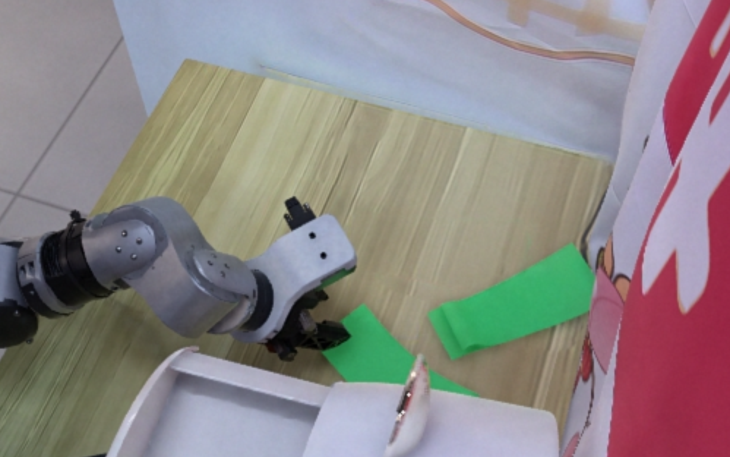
What distance is there between the spot at <315, 202> and the green strip near <561, 286> in millimeters? Digits only.

249

Which is farther out, the green strip near <561, 286> or the spot at <209, 69>?

spot at <209, 69>

Is the spot at <92, 22> nearer the camera than the spot at <389, 182>, or is it the reverse?

spot at <389, 182>

Say the depth of the spot at <315, 202>. In millimeters, please. Digits only.

929

How far are the spot at <92, 22> and the spot at <407, 363> from each other in millimeters? Digits only.

1536

